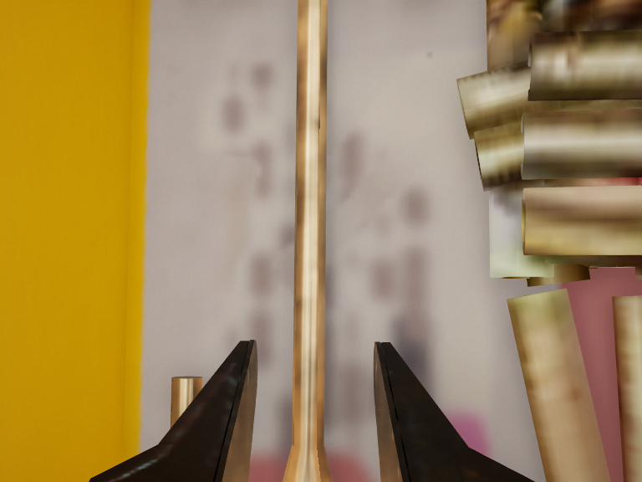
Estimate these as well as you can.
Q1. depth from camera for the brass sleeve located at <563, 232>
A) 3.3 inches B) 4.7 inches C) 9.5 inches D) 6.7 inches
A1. A

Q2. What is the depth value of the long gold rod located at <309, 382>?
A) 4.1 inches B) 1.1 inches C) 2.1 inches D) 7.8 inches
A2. A

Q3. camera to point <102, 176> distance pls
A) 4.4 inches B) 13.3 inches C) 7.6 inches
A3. A

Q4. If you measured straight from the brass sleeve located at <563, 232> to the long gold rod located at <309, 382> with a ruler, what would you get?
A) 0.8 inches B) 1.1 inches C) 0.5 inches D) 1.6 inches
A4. D

